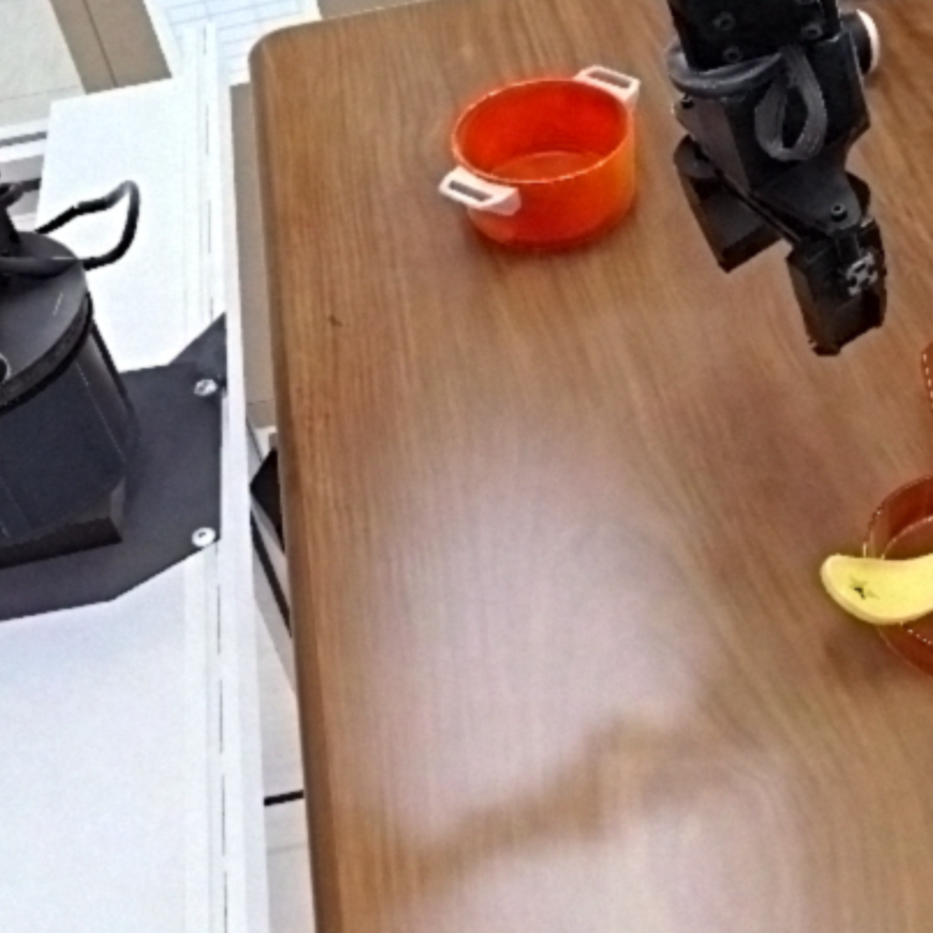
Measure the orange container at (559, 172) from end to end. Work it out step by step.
Actual size ≈ 8.4 cm
Endpoints: (454, 153), (633, 161)
Size in pixels = √((633 − 454)² + (161 − 153)²) = 179 px
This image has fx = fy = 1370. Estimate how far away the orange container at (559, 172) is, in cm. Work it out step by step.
Distance from the camera = focal length × actual size ÷ size in pixels = 1370 × 8.4 ÷ 179 = 64.3 cm
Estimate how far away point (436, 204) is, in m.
0.68
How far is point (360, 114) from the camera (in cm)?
74.5
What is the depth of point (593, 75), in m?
0.68
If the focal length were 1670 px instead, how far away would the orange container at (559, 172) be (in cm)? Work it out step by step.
Distance from the camera = focal length × actual size ÷ size in pixels = 1670 × 8.4 ÷ 179 = 78.4 cm
